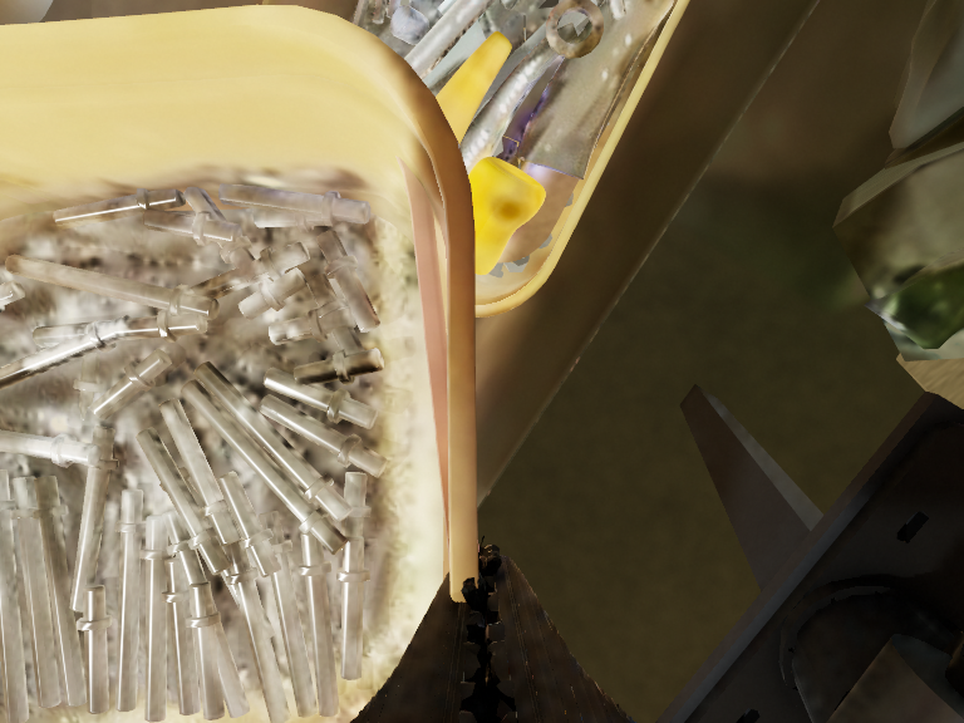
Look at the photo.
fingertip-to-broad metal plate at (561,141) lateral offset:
0.035 metres right
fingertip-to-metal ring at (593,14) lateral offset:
0.045 metres right
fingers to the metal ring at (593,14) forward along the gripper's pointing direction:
0.194 metres
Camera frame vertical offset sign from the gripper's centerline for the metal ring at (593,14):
up
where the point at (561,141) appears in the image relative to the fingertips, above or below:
above
